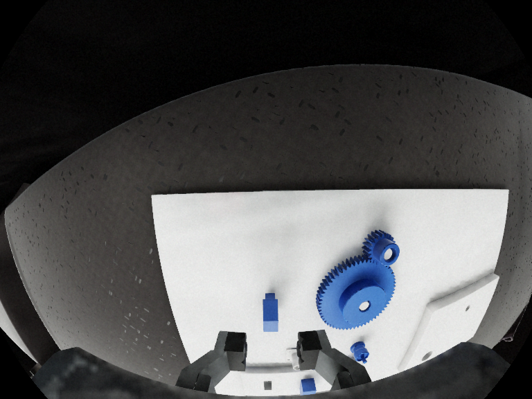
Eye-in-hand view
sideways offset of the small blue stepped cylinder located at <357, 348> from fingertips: 77 millimetres right.
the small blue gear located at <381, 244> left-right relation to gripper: Right.
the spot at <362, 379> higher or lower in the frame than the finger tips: Lower.
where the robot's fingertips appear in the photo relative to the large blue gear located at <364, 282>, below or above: Below.
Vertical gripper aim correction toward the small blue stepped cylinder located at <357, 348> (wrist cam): Down.
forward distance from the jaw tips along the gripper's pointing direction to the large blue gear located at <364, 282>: 21 millimetres.
